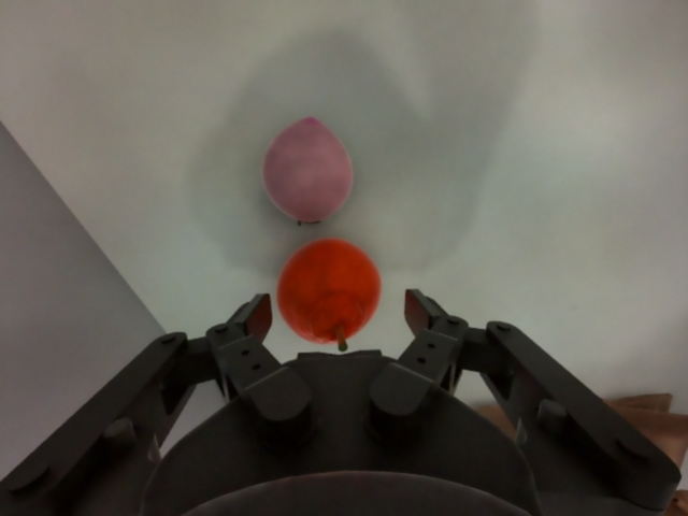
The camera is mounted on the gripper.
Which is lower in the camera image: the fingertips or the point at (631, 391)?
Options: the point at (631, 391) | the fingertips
the point at (631, 391)
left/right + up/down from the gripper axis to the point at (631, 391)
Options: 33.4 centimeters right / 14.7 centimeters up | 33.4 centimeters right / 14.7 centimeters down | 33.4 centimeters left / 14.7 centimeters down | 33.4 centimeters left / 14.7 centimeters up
33.4 centimeters right / 14.7 centimeters down
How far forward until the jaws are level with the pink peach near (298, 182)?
0.8 centimeters
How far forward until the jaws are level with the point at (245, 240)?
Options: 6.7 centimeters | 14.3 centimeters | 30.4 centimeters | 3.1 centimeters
6.7 centimeters
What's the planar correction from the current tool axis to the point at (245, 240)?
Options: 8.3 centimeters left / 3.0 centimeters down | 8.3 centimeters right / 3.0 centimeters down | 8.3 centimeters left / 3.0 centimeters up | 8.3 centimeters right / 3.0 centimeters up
8.3 centimeters left / 3.0 centimeters up
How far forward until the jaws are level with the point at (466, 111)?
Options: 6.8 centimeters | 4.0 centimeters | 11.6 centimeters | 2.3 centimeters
6.8 centimeters
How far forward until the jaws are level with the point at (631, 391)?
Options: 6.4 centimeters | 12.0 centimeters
6.4 centimeters
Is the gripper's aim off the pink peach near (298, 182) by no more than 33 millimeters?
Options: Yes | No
No
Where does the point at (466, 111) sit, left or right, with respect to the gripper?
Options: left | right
right
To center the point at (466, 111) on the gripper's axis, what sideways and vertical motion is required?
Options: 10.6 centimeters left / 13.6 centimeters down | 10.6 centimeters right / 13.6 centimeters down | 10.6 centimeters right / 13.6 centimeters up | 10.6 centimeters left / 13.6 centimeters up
10.6 centimeters right / 13.6 centimeters up
